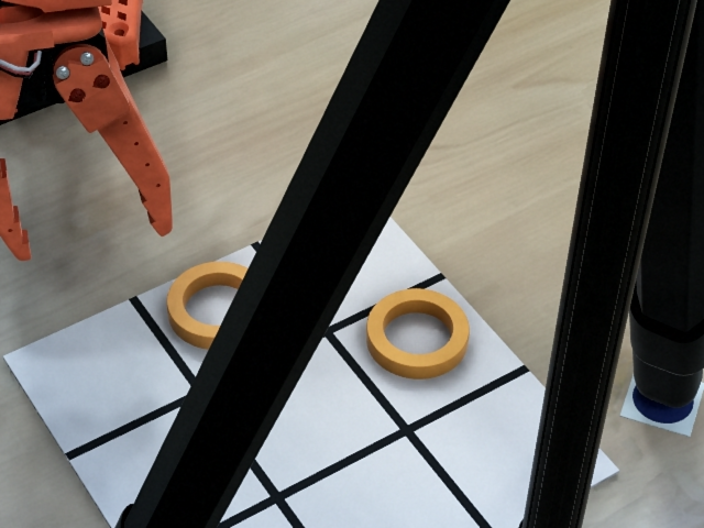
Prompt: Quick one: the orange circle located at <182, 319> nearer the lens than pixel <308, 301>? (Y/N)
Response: N

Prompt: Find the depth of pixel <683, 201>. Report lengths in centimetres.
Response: Somewhere near 47.5 centimeters.

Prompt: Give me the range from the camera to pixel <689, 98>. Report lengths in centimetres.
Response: 41.9 centimeters from the camera.

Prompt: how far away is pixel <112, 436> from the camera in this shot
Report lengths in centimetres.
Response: Pixel <112, 436> sits about 62.4 centimeters away.

